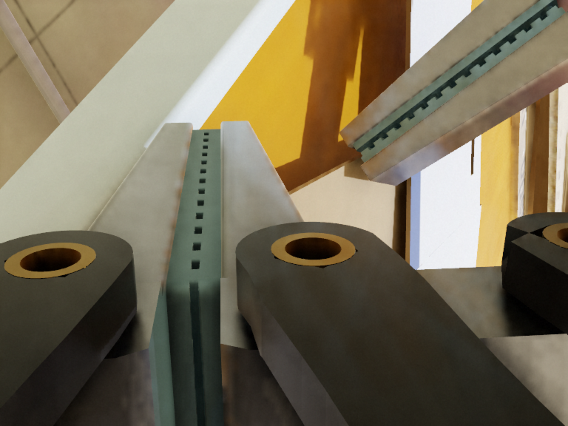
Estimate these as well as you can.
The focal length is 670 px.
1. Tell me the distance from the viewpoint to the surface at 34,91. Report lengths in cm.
97.6 cm
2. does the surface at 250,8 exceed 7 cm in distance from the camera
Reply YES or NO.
YES
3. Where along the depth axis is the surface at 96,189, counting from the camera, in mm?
120 mm
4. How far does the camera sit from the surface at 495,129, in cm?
41.8 cm
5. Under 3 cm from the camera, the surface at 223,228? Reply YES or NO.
NO
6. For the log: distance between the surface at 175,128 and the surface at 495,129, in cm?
34.6 cm
